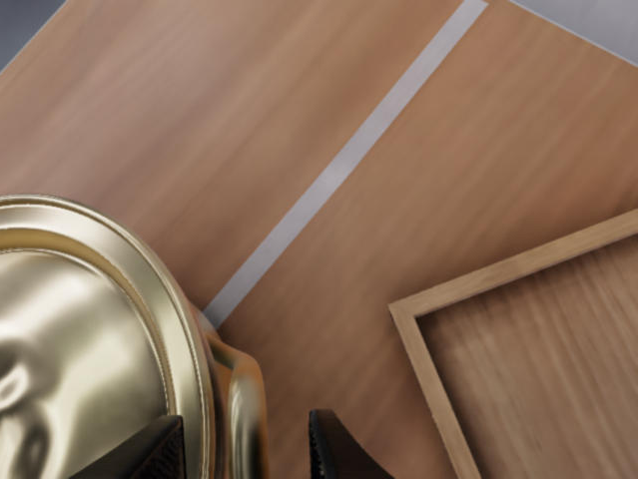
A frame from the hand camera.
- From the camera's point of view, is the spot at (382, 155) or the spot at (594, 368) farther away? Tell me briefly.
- The spot at (382, 155).
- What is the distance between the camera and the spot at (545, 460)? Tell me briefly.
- It's about 16.3cm away.
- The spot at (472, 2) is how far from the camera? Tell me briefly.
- The depth is 22.6cm.
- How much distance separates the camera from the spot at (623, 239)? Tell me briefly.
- Maybe 17.6cm.
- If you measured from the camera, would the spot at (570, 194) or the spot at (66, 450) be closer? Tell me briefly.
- Should be the spot at (66, 450).
